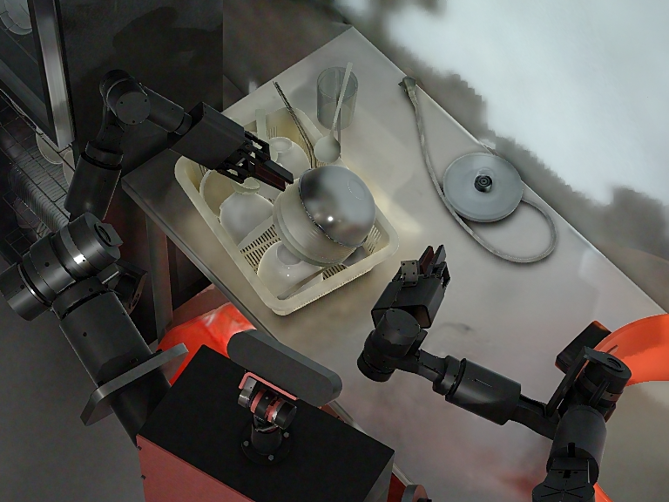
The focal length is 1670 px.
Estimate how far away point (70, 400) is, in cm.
379.7
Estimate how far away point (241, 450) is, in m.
2.271
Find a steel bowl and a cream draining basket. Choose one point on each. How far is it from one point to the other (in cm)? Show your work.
Steel bowl: at (330, 206), depth ≈ 293.0 cm
Cream draining basket: at (190, 178), depth ≈ 311.2 cm
Offset in the image plane ≈ 26.8 cm
Depth offset = 311.2 - 293.0 = 18.2 cm
Total distance = √(offset in the image plane² + depth offset²) = √(26.8² + 18.2²) = 32.4 cm
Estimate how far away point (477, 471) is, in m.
2.897
